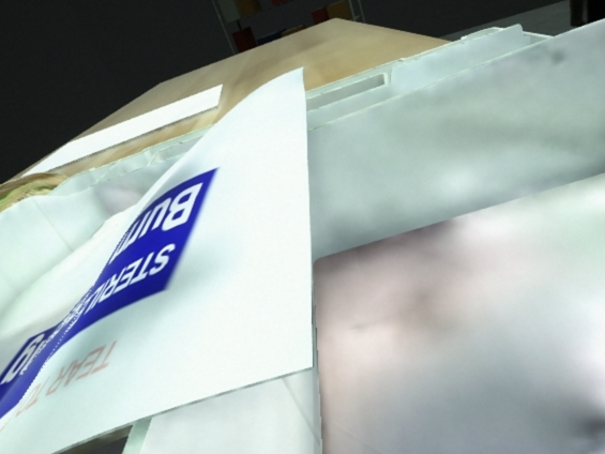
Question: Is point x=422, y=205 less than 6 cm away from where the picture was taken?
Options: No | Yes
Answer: No

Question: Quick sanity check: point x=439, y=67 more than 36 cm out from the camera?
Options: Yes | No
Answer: No

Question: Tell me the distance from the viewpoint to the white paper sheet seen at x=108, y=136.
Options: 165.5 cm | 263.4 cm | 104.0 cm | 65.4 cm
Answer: 65.4 cm

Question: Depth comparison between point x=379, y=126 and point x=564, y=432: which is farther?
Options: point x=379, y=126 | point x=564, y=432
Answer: point x=379, y=126

